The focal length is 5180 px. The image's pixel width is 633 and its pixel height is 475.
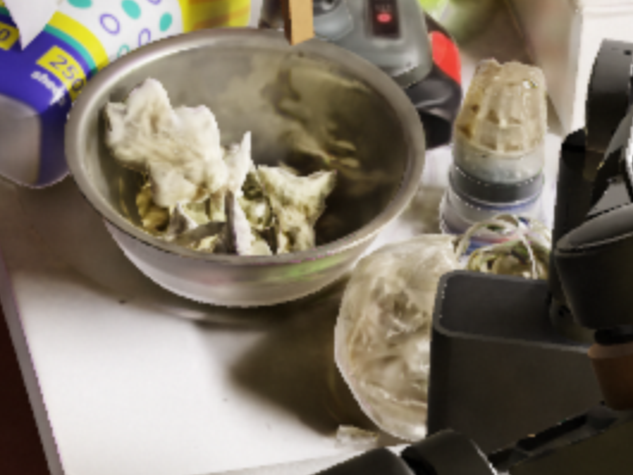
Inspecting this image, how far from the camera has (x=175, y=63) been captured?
9.111 ft

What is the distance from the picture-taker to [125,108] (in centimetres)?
273.5

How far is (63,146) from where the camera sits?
2.76 meters

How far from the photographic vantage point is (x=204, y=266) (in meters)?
2.66

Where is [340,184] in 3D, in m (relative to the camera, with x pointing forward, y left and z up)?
(2.778, -0.013, 0.028)

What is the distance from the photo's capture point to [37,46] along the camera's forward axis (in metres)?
2.76

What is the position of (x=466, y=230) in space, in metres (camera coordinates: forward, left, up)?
(2.751, -0.080, 0.004)

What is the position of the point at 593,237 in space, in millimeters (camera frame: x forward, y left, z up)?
(1989, -106, 0)

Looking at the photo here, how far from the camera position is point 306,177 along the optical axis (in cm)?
275.9

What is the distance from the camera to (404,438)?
2.64 metres

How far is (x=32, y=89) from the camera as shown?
2.75m

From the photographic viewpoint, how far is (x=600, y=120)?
228.5 cm
